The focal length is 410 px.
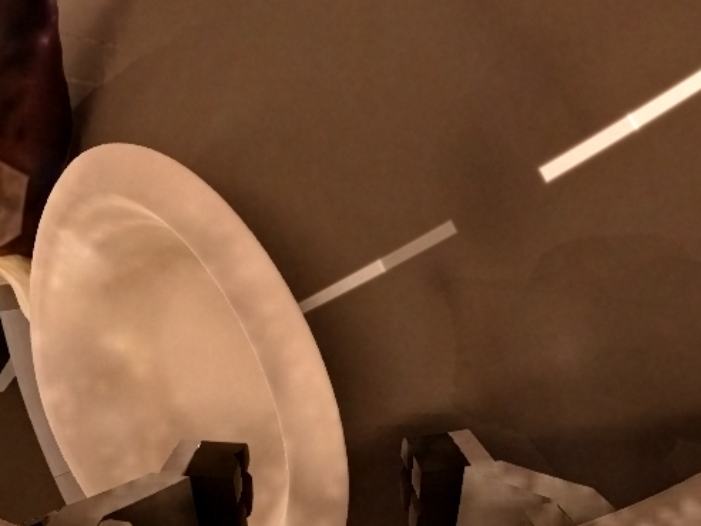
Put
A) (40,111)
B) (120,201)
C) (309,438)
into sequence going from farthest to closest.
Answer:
(40,111)
(120,201)
(309,438)

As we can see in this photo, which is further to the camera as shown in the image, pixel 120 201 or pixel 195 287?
pixel 195 287

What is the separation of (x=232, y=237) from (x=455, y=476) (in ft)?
0.20

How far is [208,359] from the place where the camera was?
0.463ft

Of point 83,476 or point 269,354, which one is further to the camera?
point 83,476

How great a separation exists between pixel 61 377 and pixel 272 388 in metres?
0.12

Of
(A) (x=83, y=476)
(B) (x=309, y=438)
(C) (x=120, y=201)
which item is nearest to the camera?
(B) (x=309, y=438)

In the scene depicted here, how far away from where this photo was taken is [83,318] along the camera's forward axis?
142 millimetres

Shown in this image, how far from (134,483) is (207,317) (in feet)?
0.28

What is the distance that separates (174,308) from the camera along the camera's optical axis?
0.15 m

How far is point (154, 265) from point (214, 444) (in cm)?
9.1

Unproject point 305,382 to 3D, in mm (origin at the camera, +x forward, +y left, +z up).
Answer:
(70, 8, -21)

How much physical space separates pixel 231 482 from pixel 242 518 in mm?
11

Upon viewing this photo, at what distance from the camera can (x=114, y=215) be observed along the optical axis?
11.4 cm

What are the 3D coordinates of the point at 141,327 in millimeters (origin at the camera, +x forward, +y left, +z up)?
(156, 87, -28)

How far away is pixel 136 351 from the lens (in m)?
0.16

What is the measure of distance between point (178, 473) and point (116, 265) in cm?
10.4

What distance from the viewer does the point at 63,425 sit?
132 millimetres

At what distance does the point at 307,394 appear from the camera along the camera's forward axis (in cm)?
7.0

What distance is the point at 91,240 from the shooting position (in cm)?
12.6

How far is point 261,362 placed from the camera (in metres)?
0.07

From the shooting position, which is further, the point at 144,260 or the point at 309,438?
the point at 144,260

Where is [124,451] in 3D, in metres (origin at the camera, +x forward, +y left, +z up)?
(0.140, 0.092, -0.079)
